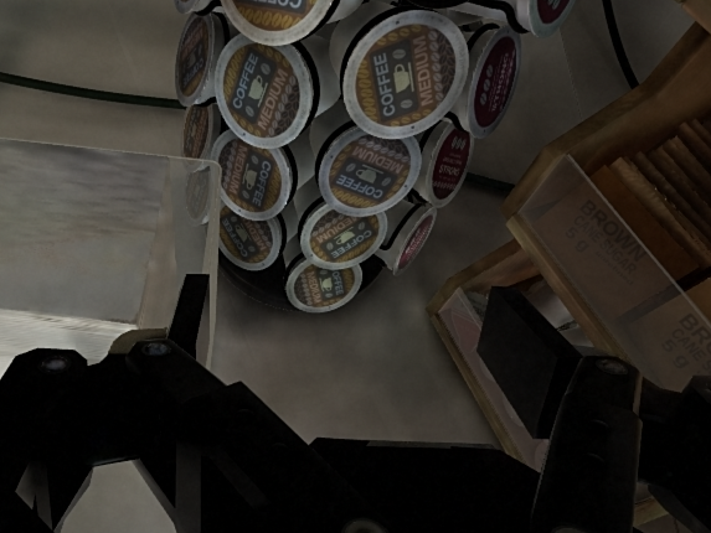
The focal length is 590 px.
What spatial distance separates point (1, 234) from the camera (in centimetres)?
21.8

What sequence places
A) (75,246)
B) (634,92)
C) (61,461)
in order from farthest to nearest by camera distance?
1. (634,92)
2. (75,246)
3. (61,461)

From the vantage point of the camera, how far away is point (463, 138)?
1.093 ft

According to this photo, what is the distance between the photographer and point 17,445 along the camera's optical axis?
82 millimetres

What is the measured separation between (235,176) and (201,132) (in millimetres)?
52

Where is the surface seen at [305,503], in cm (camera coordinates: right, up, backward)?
(-0.7, -3.0, -7.6)

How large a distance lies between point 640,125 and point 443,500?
0.273m

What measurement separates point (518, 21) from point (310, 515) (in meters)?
0.221

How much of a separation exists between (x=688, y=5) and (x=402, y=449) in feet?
0.661

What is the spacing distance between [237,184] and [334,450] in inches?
9.04

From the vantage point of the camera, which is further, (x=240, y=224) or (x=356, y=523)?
(x=240, y=224)

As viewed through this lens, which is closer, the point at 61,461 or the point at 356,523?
the point at 356,523

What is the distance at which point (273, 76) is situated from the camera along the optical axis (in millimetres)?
247

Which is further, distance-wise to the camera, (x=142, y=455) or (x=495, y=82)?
(x=495, y=82)

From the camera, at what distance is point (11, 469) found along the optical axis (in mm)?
77

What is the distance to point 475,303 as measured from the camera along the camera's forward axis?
1.388 feet

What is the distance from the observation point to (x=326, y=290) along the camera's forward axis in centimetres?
38.8

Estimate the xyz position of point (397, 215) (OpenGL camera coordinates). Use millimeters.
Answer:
(23, 32, -380)

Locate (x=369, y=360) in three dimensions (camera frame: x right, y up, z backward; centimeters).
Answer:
(0.7, -6.6, -42.8)

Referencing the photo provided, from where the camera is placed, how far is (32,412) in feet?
0.292

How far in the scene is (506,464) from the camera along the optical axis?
10.1 centimetres

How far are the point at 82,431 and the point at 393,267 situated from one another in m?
0.290

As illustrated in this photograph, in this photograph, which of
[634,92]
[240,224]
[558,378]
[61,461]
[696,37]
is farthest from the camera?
[240,224]
